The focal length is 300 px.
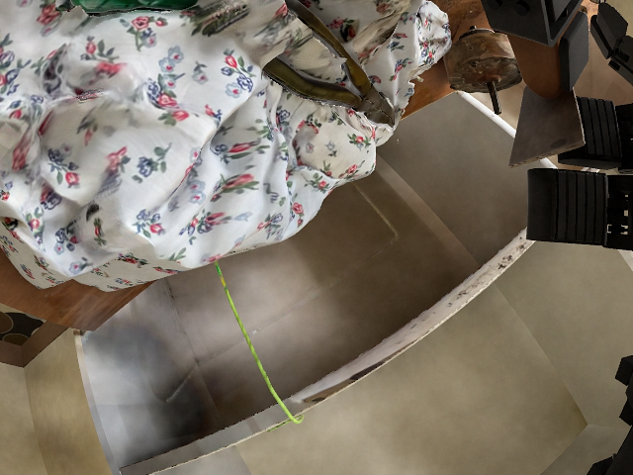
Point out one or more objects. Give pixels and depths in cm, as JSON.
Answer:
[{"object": "pliers", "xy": [283, 74], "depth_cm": 18.1}]

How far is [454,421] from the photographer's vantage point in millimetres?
443

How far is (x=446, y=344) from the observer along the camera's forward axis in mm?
512

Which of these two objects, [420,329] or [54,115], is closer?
[54,115]

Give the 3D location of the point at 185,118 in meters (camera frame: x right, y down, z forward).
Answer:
(-0.068, -0.062, 0.136)

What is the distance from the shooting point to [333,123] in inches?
8.95

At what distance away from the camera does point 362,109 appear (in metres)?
0.257

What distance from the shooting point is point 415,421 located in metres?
0.460

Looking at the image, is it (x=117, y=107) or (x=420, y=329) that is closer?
(x=117, y=107)

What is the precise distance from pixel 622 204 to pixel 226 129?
0.214 m

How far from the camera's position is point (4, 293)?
0.172 m

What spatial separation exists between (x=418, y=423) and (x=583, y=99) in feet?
1.839

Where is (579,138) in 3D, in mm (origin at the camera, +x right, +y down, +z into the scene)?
(70, -26, 55)

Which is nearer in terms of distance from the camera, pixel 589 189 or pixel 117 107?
pixel 589 189

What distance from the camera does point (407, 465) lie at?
1.385 feet

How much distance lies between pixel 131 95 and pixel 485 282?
1.002 ft

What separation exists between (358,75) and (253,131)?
10.1cm

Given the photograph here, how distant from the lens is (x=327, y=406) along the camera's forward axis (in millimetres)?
503
